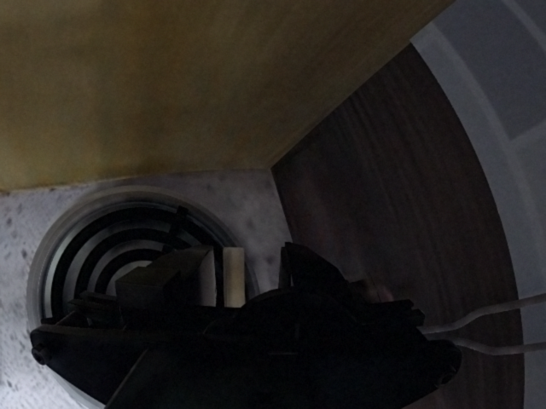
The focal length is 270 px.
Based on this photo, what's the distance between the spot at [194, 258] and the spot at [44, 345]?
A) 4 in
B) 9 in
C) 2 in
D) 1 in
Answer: C) 2 in
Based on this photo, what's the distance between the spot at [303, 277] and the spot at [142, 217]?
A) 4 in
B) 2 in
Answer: A) 4 in
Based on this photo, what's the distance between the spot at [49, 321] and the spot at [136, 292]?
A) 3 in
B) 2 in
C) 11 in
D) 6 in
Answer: A) 3 in
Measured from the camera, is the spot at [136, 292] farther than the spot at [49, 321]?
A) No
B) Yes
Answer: A) No
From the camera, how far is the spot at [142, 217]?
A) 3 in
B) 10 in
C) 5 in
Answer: C) 5 in
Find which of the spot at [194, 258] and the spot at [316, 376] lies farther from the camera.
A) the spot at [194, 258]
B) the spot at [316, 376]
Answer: A) the spot at [194, 258]
